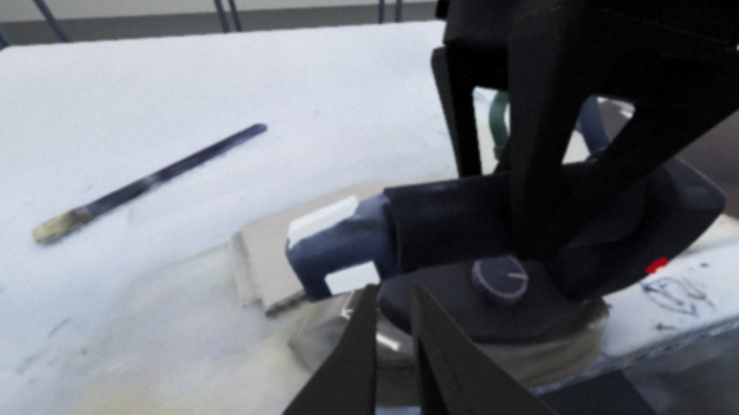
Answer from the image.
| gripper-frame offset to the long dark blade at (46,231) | 27.5 cm left, then 5.9 cm down, then 13.2 cm forward. |
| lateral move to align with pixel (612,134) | 28.5 cm right. |
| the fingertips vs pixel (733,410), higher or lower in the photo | Higher. |
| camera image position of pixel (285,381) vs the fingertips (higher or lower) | Lower. |
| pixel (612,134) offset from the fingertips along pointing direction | 27.1 cm. |
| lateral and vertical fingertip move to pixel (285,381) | 5.7 cm left, then 10.0 cm down. |
